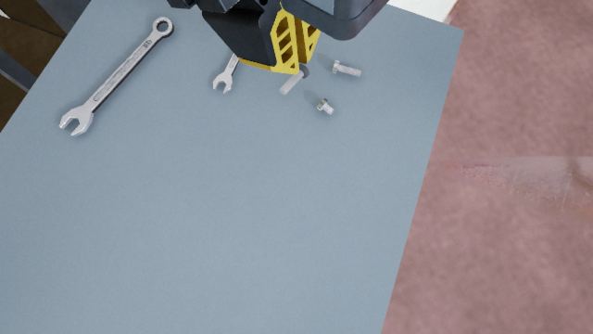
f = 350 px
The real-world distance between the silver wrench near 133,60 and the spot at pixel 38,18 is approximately 180.8 cm.
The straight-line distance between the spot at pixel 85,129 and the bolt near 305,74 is 18.7 cm.
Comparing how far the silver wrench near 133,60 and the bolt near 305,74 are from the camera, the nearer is the bolt.
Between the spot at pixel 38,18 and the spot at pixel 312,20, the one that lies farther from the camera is the spot at pixel 38,18.
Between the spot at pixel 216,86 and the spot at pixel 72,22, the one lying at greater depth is the spot at pixel 72,22.
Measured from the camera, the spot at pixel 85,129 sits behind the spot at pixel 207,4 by 11.5 cm.
